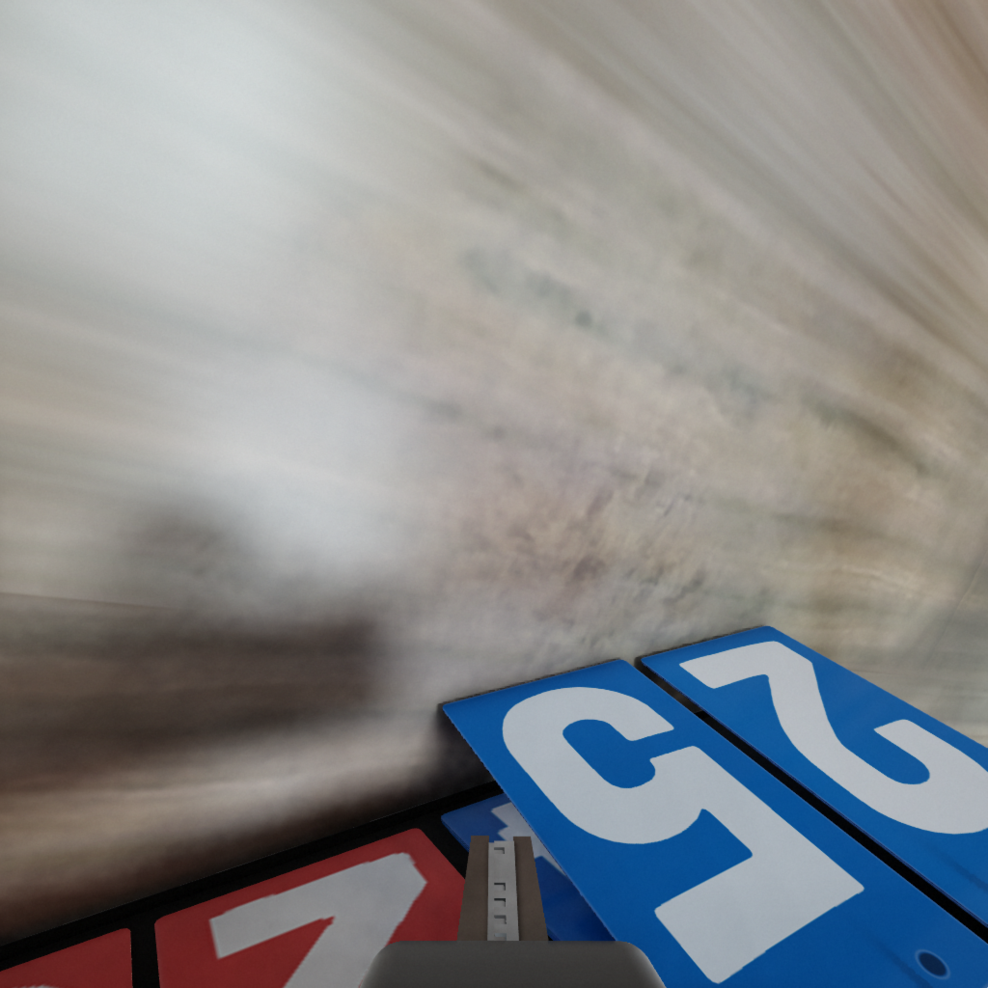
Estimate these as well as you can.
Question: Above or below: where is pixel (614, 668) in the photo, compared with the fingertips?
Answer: above

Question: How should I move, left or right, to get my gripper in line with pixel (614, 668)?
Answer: right

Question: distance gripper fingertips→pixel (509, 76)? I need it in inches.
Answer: 7.1

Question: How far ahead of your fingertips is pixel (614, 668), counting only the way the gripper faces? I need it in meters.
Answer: 0.123

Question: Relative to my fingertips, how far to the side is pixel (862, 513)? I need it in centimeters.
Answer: 17.7 right

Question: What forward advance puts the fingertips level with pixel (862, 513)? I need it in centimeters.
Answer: 19.1

